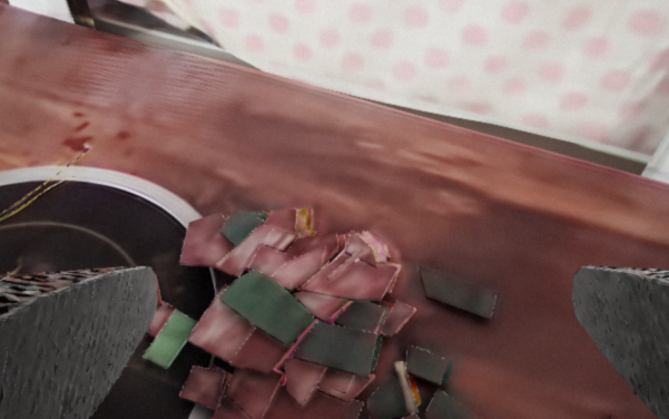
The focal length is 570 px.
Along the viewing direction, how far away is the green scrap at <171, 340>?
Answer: 37.2 centimeters.
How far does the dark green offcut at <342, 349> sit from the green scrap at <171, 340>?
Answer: 11.3 centimeters.
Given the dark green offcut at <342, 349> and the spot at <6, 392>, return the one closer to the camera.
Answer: The spot at <6, 392>.
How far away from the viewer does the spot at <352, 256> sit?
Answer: 39.5 centimeters.
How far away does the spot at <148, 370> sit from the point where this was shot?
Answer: 36.1 centimeters.
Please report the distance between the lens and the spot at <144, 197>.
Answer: 46.1 centimeters.
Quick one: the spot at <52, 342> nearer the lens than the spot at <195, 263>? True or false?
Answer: True.
